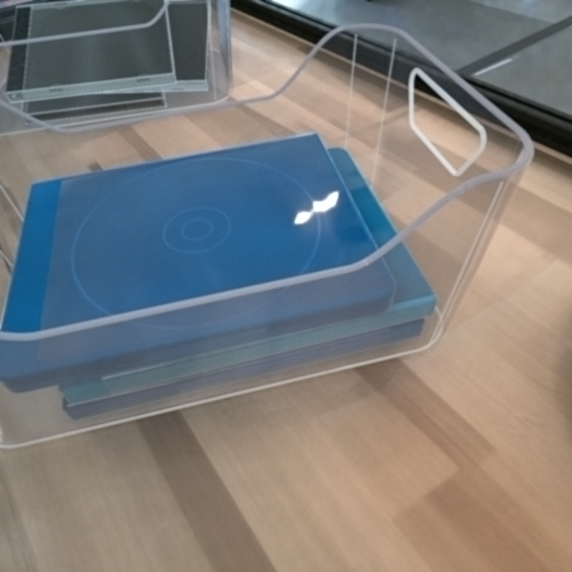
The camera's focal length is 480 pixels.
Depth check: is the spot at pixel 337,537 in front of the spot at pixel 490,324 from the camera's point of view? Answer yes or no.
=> yes
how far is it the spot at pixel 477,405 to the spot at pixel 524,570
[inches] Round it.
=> ~3 inches
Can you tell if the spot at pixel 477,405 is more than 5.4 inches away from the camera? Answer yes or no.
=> yes
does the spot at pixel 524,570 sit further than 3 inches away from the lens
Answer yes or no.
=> yes
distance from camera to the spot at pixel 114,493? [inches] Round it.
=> ~8 inches
